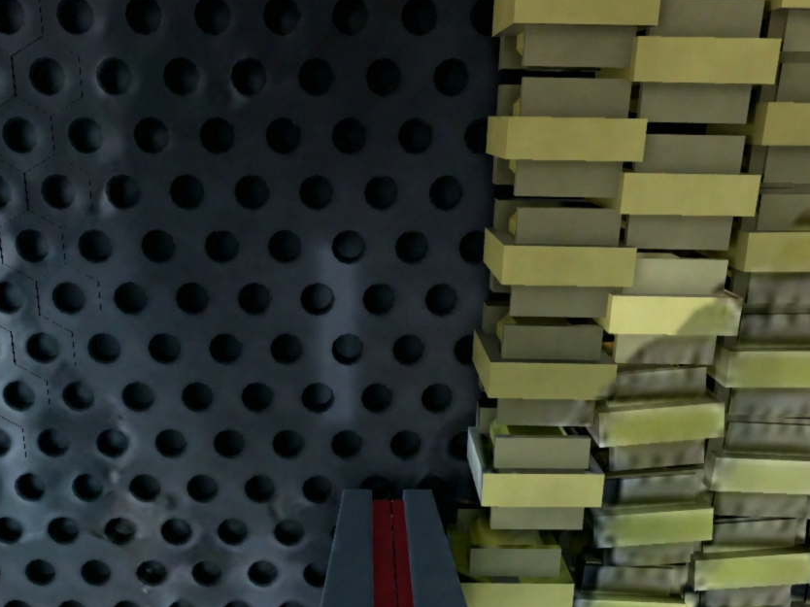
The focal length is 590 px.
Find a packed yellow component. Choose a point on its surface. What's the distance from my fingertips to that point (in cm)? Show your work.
Where the fingertips would meet: at (387, 561), depth ≈ 9.7 cm
Packed yellow component: at (580, 136), depth ≈ 7.5 cm
Forward = object depth - fingertip depth = 7.5 - 9.7 = -2.2 cm
Right of the fingertips ≈ 2.4 cm
Down from the fingertips ≈ -6.6 cm
Total distance = √(forward² + right² + down²) = √((-2.2)² + 2.4² + (-6.6)²) = 7.4 cm
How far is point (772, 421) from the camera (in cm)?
8.6
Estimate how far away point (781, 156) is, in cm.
7.7
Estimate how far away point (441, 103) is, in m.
0.09
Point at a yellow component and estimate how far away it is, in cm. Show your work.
Pixel: (544, 466)
Edge pixels: (469, 464), (599, 465)
Span in the image = √((599 - 469)² + (465 - 464)²) = 130 px
Actual span ≈ 1.9 cm
Distance from the camera = focal length · actual span / span in the image = 590 · 1.9 / 130 = 8.6 cm
